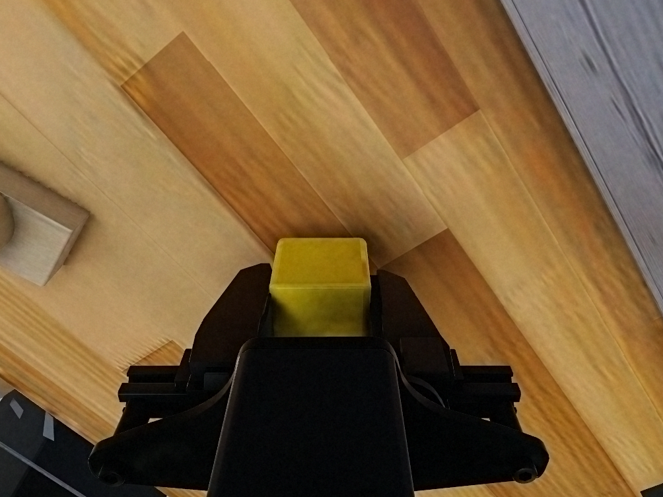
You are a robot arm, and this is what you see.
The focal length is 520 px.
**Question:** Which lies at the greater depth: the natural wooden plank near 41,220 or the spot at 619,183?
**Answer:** The natural wooden plank near 41,220

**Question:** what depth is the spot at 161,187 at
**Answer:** Around 0.185 meters

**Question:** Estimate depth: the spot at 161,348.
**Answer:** Around 0.223 meters

